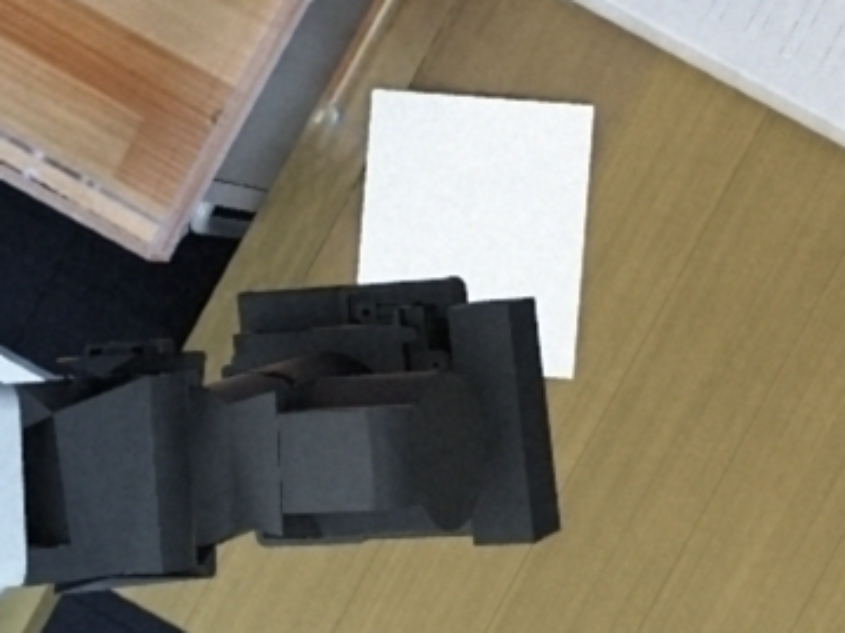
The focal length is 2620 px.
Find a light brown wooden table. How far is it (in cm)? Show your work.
Position in the image: (304, 182)
Edge pixels: (295, 143), (360, 179)
Span in the image = √((360 − 295)² + (179 − 143)²) = 74 px
Physical span ≈ 3.8 cm
Distance = focal length × physical span ÷ span in the image = 2620 × 3.8 ÷ 74 = 134.5 cm
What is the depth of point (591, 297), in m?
1.35
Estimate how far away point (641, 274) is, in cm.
135.1
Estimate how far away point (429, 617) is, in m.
1.35
